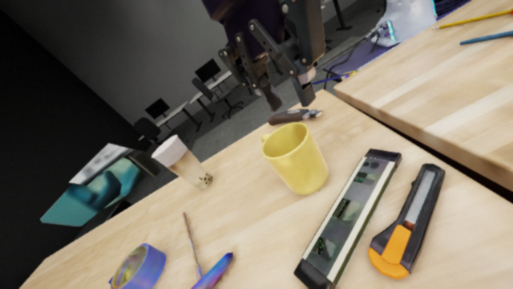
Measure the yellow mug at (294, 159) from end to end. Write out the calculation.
True size ≈ 12.7 cm
Edges: (278, 128), (311, 193)
Size in pixels = √((311 − 278)² + (193 − 128)²) = 73 px
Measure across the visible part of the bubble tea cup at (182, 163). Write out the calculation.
True size ≈ 17.4 cm
Edges: (162, 143), (206, 188)
Size in pixels = √((206 − 162)² + (188 − 143)²) = 63 px
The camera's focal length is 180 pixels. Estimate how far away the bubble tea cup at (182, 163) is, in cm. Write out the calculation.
Distance from the camera = focal length × true size ÷ size in pixels = 180 × 17.4 ÷ 63 = 49.7 cm
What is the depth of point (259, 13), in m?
0.169
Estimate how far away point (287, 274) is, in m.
0.241
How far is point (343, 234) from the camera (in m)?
0.224
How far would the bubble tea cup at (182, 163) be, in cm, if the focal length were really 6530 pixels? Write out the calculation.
Distance from the camera = focal length × true size ÷ size in pixels = 6530 × 17.4 ÷ 63 = 1803.5 cm
